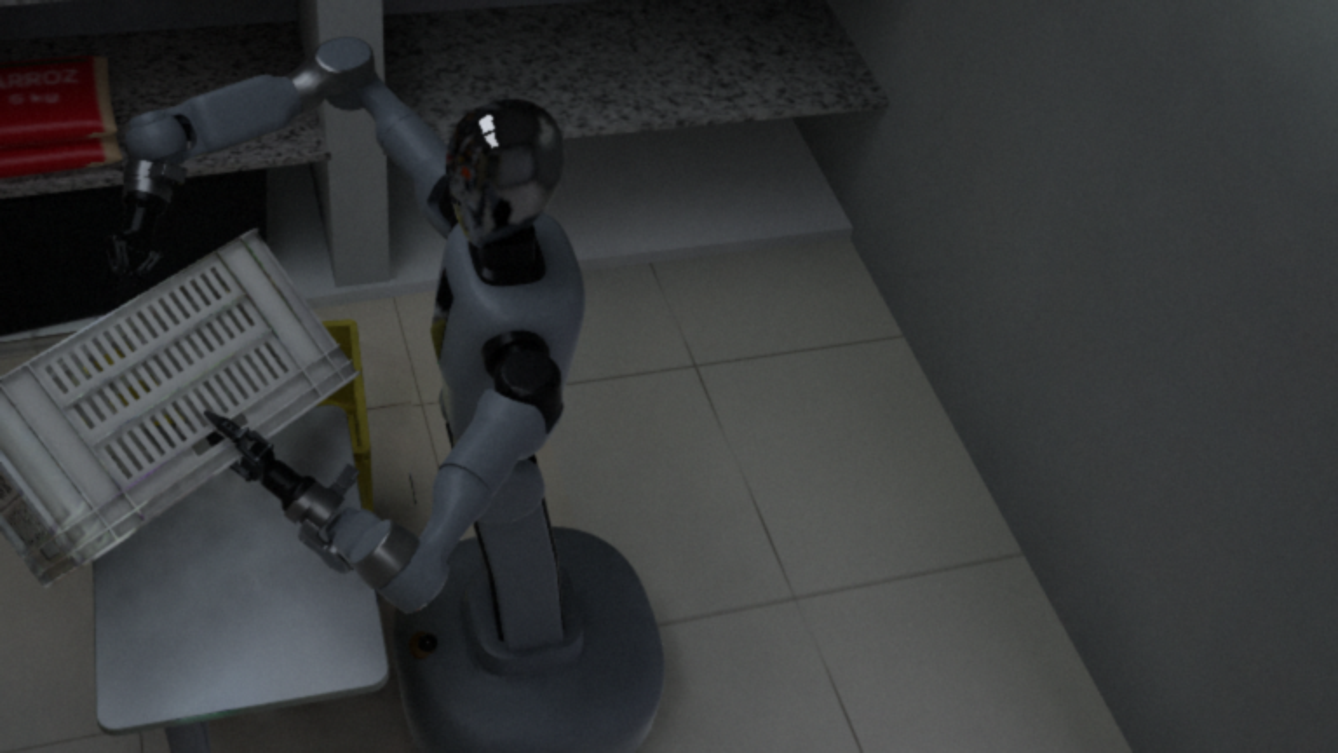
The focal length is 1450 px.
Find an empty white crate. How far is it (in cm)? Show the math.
Location: (250, 372)
Edge pixels: (91, 324), (203, 484)
Size in pixels = sqrt((203 - 91)^2 + (484 - 324)^2) = 195 px
Actual size ≈ 29.7 cm
Distance from the camera = focal length * actual size / size in pixels = 1450 * 29.7 / 195 = 220.8 cm
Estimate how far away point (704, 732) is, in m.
3.261
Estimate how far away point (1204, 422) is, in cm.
294.2
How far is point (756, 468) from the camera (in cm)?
380.3
